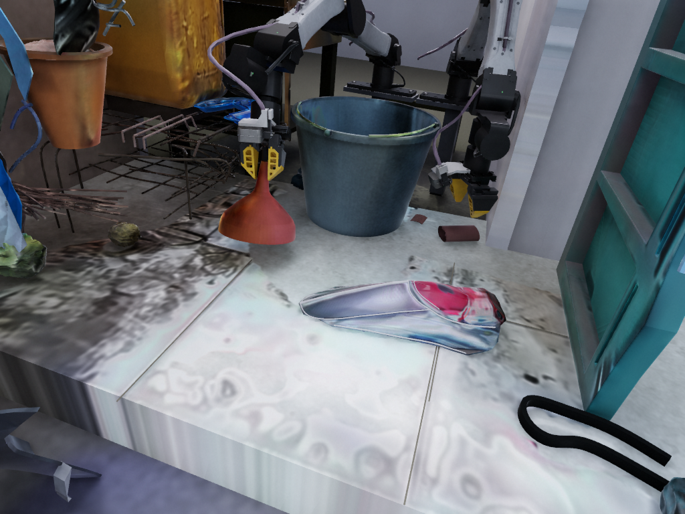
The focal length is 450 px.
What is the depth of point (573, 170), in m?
0.94
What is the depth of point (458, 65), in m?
1.17
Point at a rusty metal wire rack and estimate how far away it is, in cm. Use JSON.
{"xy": [199, 142], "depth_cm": 89.9}
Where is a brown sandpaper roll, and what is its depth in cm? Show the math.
Pixel: (453, 233)
Edge pixels: (438, 234), (478, 233)
Size in the image = sqrt((478 - 438)^2 + (234 - 233)^2) = 40 px
Real size ≈ 9.5 cm
Depth = focal length * real size / size in the image = 450 * 9.5 / 40 = 106.9 cm
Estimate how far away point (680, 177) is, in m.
0.53
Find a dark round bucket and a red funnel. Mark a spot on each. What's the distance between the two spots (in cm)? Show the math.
Dark round bucket: pixel (342, 178), depth ≈ 95.2 cm
Red funnel: pixel (261, 227), depth ≈ 84.5 cm
Gap in the image plane ≈ 18.8 cm
Depth gap = 95.2 - 84.5 = 10.7 cm
Total distance = sqrt(gap in the image plane^2 + depth gap^2) = sqrt(18.8^2 + 10.7^2) = 21.6 cm
